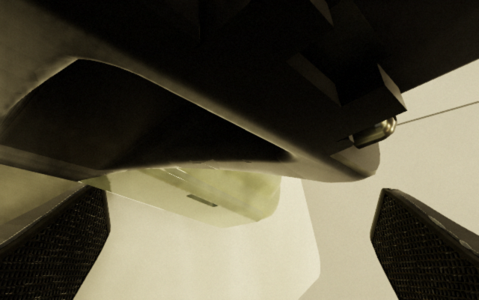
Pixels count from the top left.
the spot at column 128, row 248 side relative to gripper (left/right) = Left.
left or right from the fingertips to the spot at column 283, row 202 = Right.
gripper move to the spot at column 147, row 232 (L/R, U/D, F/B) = 4.8 centimeters left, then 3.5 centimeters down, then 2.7 centimeters forward.
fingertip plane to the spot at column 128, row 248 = 1.4 centimeters.
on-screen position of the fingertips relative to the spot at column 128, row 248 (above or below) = Above.
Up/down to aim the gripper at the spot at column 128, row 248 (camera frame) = Down.
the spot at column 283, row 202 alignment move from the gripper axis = 4.3 centimeters right, then 12.6 centimeters down.
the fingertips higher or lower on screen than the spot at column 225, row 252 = Higher.
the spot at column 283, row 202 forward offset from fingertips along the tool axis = 19.2 centimeters.
